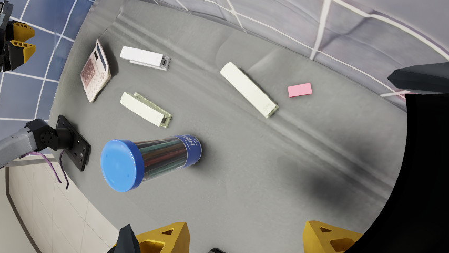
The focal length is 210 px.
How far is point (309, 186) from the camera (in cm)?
37.3
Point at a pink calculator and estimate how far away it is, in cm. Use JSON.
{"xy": [93, 74], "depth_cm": 48.7}
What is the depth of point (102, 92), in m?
0.496
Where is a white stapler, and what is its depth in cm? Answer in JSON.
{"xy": [163, 60], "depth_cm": 42.9}
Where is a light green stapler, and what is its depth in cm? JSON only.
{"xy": [257, 99], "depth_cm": 36.3}
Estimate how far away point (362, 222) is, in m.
0.344
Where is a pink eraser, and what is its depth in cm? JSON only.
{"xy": [305, 88], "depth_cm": 37.4}
